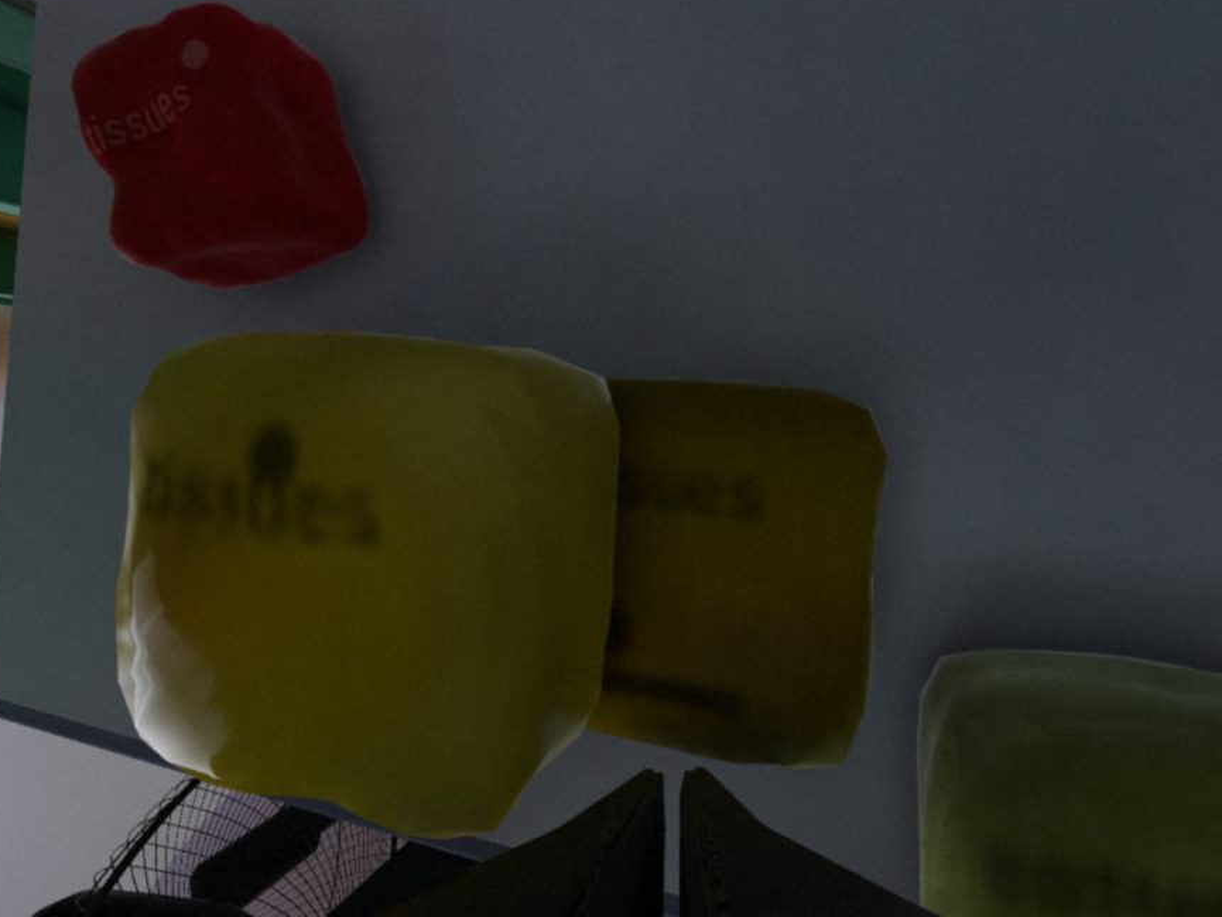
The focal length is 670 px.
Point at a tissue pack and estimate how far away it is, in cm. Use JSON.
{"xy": [384, 485], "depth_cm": 13.1}
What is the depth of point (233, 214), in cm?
22.4
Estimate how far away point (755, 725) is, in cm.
17.6
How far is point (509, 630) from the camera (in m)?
0.13
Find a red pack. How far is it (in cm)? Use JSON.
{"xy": [195, 98], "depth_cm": 22.6}
